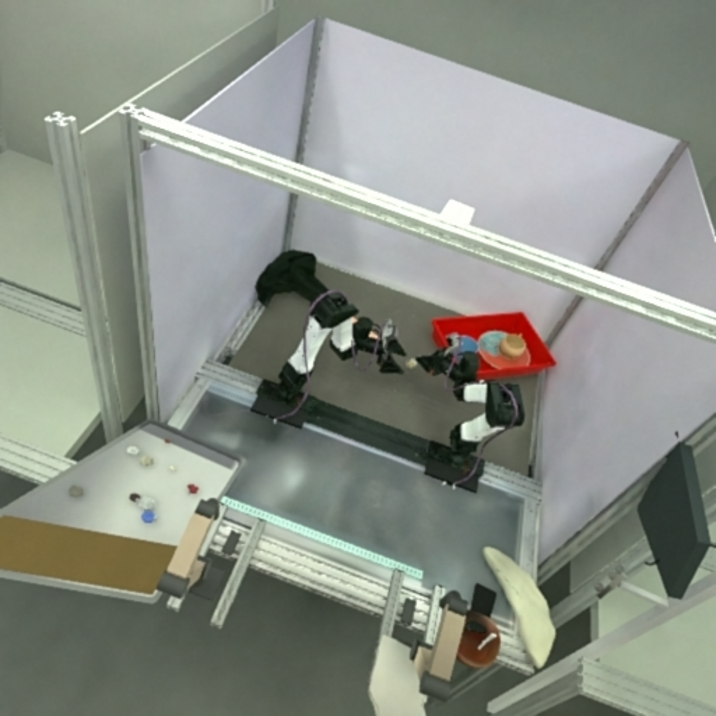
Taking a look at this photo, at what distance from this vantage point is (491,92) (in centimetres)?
187.0

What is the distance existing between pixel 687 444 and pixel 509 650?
74.8 centimetres

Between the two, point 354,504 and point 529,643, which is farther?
point 354,504

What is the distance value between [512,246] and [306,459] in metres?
1.021

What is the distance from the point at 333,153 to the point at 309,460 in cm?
116.7

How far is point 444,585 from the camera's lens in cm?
163.0

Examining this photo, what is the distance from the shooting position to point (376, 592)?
1.572 metres

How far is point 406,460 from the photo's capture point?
74.29 inches

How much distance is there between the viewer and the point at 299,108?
2.006m

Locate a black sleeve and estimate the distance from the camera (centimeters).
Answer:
(290, 271), 230.3 centimeters

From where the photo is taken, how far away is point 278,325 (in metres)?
2.180

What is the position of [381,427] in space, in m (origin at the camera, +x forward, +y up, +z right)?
(1.958, -0.238, 0.079)

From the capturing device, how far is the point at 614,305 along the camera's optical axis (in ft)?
3.449

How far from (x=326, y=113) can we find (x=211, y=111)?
826 millimetres

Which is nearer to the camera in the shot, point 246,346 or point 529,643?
point 529,643

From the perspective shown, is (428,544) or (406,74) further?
(406,74)

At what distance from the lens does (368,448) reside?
74.32 inches

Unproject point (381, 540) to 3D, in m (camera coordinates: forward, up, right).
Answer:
(1.680, -0.538, 0.068)
